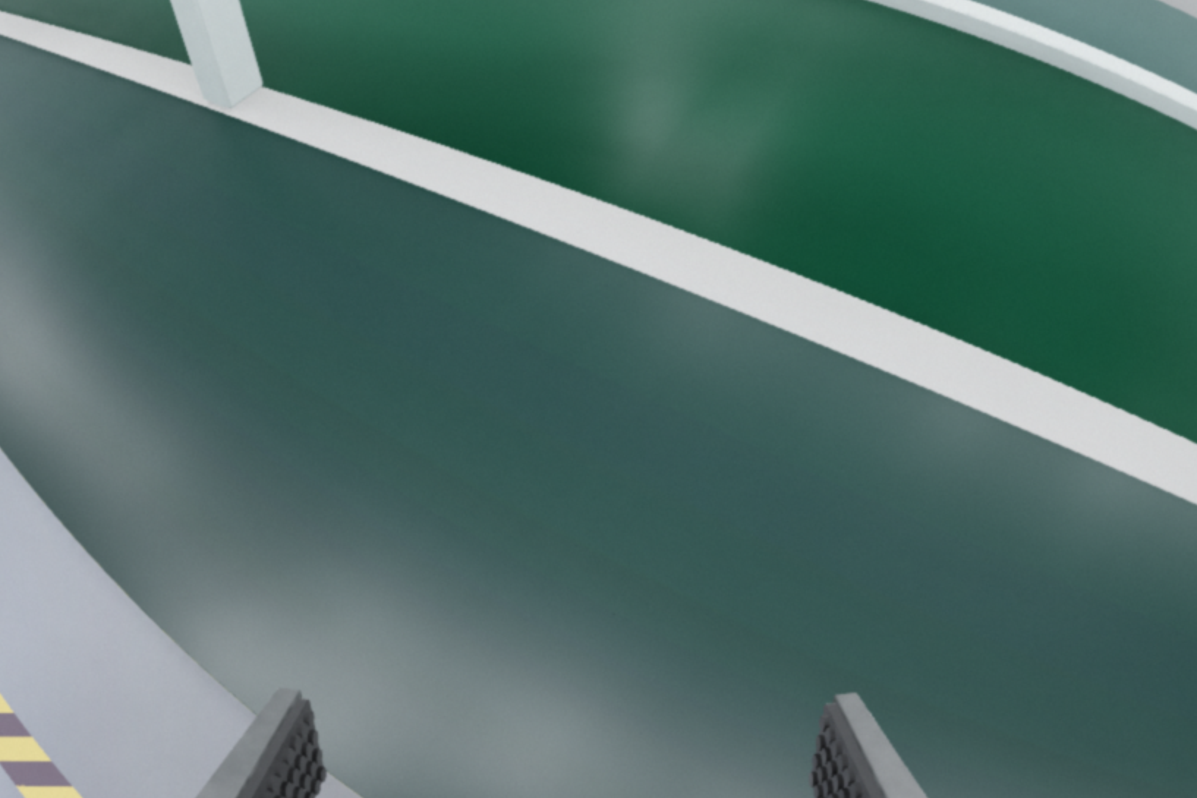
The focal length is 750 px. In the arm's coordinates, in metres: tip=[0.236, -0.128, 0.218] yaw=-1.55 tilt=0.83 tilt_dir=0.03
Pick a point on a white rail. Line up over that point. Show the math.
White rail: pixel (803, 296)
Going straight down, the gripper lands at: (580, 771)
Gap right in the picture ~ 0.122 m
Gap up in the picture ~ 0.238 m
Picture right, in the arm's axes = (cos(yaw), sin(yaw)) = (cos(-1.55), sin(-1.55)) = (0.021, -1.000)
Picture up, in the arm's axes = (-sin(yaw), cos(yaw)) = (1.000, 0.021)
Move = gap right * picture right + gap up * picture up = 0.122 * (0.021, -1.000) + 0.238 * (1.000, 0.021) = (0.241, -0.117) m
New position = tip + move = (0.236, -0.128) + (0.241, -0.117) = (0.477, -0.245) m
Distance to move = sqrt(0.241**2 + (-0.117)**2) = 0.268 m
Already lined up (within 0.02 m)? 0.268 >= 0.02, so no
